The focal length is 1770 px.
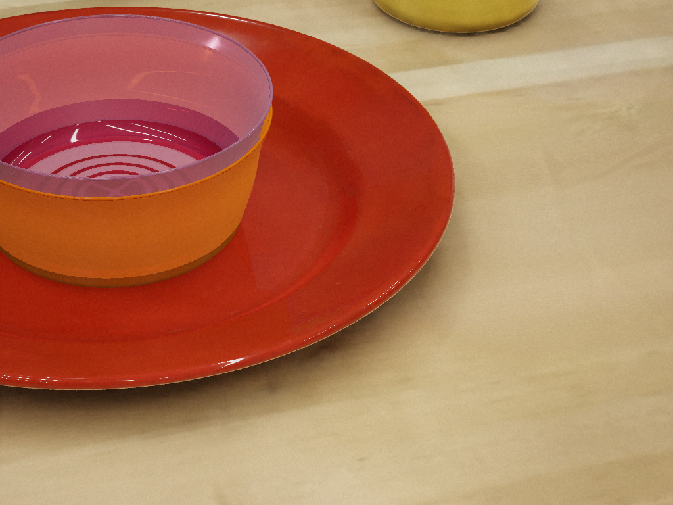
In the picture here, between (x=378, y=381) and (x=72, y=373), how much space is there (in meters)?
0.11

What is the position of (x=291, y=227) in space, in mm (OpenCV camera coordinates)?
(-17, -10, 673)

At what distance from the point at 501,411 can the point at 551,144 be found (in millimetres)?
176

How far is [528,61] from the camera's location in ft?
2.61

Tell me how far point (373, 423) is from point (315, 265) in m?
0.08

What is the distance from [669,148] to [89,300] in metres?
0.26

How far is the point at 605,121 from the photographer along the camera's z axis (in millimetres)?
753

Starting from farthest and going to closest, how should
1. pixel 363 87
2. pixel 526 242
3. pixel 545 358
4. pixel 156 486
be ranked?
pixel 363 87
pixel 526 242
pixel 545 358
pixel 156 486

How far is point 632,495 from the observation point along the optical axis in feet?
1.84

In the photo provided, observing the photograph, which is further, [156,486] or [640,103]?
[640,103]

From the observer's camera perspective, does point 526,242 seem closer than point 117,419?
No

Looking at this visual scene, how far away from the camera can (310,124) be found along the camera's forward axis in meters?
0.72

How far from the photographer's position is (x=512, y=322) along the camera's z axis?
635 millimetres

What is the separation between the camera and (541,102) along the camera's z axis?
76.4cm

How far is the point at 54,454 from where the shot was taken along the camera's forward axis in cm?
57.0

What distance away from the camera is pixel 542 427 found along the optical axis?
58.8 cm

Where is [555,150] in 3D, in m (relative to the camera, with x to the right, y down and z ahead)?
(0.091, -0.042, 0.733)
